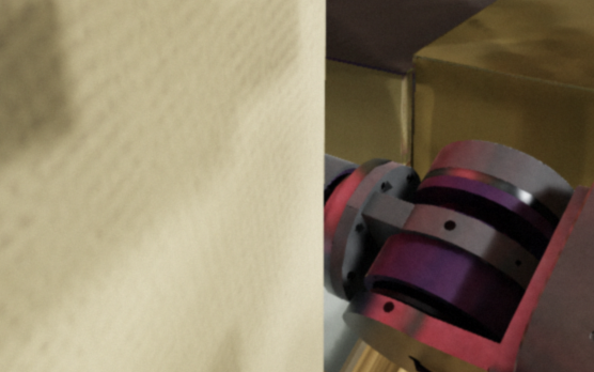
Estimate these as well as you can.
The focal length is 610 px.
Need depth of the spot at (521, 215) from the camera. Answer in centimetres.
42.0
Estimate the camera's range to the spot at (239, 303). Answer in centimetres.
14.4
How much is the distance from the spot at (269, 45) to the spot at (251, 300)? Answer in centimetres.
6.2
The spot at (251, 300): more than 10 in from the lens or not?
Nope.
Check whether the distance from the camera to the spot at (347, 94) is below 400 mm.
Nope.
